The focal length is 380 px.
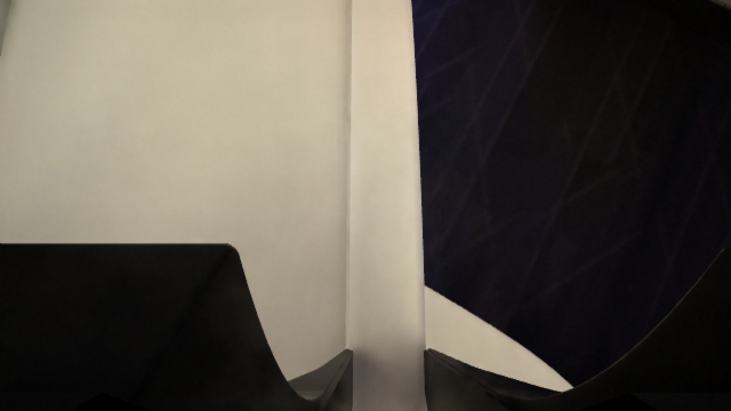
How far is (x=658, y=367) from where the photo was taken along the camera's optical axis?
0.101 feet

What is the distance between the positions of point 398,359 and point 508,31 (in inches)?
47.88

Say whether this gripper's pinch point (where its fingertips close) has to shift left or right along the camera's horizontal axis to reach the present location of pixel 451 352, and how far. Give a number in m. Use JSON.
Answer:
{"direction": "right", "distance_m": 0.046}

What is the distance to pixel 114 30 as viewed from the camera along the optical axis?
6.31 inches

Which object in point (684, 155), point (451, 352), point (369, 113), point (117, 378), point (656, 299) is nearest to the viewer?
point (117, 378)

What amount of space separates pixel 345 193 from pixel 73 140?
0.369ft

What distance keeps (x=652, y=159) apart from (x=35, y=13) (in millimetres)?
1266

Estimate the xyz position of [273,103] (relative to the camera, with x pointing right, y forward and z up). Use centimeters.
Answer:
(-3.7, 15.0, 4.1)

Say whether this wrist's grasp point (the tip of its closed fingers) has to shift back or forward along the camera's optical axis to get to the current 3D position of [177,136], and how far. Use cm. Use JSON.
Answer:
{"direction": "forward", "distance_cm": 2.1}

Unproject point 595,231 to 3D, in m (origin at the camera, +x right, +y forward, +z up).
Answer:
(0.604, 0.988, -0.067)

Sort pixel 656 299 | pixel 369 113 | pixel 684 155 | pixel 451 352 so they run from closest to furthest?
1. pixel 369 113
2. pixel 451 352
3. pixel 656 299
4. pixel 684 155

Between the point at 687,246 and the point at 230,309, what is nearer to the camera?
the point at 230,309

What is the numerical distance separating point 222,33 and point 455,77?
1.031 m

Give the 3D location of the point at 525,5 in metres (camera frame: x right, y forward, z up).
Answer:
(0.484, 1.135, 0.604)

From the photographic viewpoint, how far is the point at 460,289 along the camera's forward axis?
0.965 meters

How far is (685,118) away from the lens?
1049 millimetres

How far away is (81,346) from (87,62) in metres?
0.188

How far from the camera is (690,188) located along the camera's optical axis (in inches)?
39.63

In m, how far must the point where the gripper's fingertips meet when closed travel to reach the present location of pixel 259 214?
0.069

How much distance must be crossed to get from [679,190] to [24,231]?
4.258ft

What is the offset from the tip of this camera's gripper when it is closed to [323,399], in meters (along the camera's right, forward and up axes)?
(-0.014, -0.064, 0.020)

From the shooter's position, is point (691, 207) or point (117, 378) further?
point (691, 207)

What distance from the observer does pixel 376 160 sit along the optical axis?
0.138 meters

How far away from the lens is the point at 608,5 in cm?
112.9

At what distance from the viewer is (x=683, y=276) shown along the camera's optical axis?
95.9 cm

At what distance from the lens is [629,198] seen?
100.5cm

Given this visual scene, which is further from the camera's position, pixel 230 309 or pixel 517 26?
pixel 517 26
